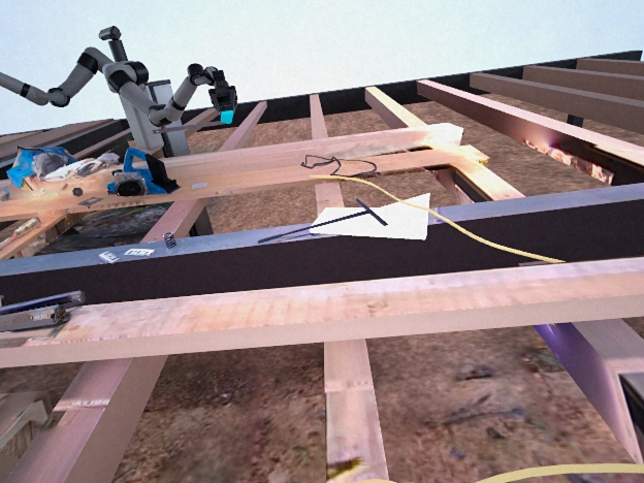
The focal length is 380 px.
At what distance from the camera does the blue power planer at 124,183 appear? Use cm. A rough figure will do. Answer: Approx. 135 cm.
How far is the white work glove at 65,173 to the blue power planer at 124,183? Use cm. A rough figure will do. Answer: Approx. 37 cm.
The wooden beam at 122,323 and the white flat panel at 415,220: distance? Use cm. A rough figure will do. Answer: Approx. 71 cm.
By what amount is the white flat panel at 415,220 deeper than the wooden beam at 122,323? Use cm. A rough figure will do. Answer: Approx. 13 cm.
Based on this photo, what's the distance between the point at 34,178 and the point at 242,328? Use cm. A rough figure will do. Answer: Approx. 132 cm.
Which is the more faraway one, the white work glove at 65,173 or the point at 476,289? Answer: The white work glove at 65,173.
From the camera's point of view, which is nearer: the point at 242,328 or the point at 383,215? Answer: The point at 242,328.
From this vantage point, how far off is the point at 34,178? Use cm. A rough figure will do. Answer: Approx. 152 cm.
